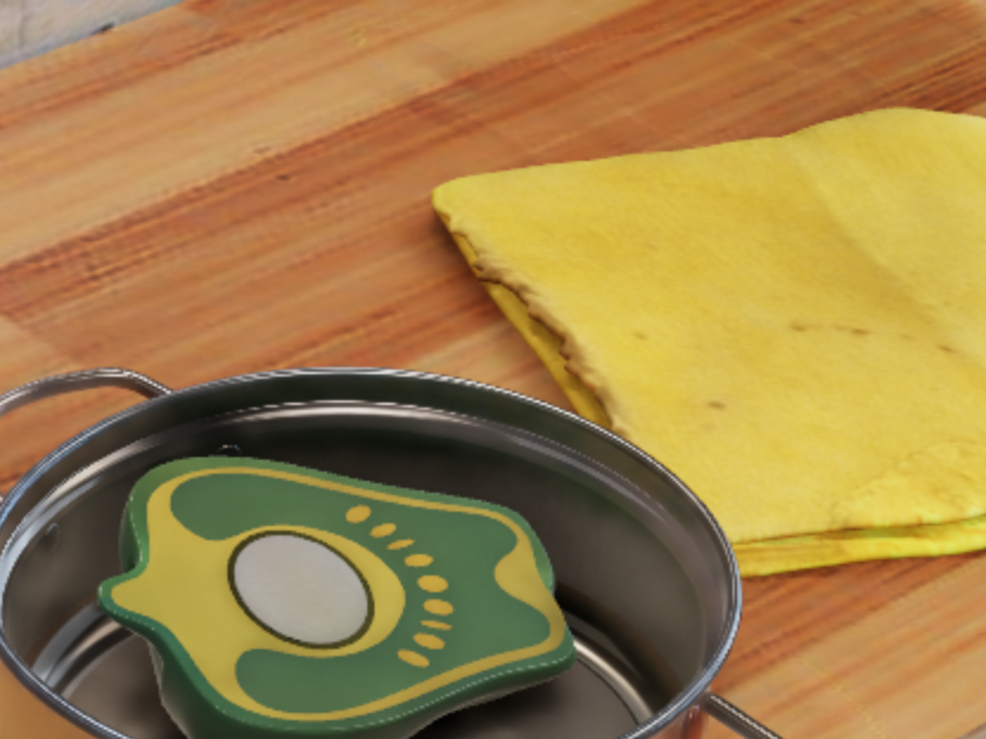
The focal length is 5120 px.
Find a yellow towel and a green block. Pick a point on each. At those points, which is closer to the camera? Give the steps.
Yellow towel: pixel (847, 309), depth ≈ 78.0 cm
Green block: pixel (359, 598), depth ≈ 67.6 cm
Depths: 67.6 < 78.0
Answer: green block
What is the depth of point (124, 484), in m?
0.695
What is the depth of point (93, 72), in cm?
84.3
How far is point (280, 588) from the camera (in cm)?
67.2
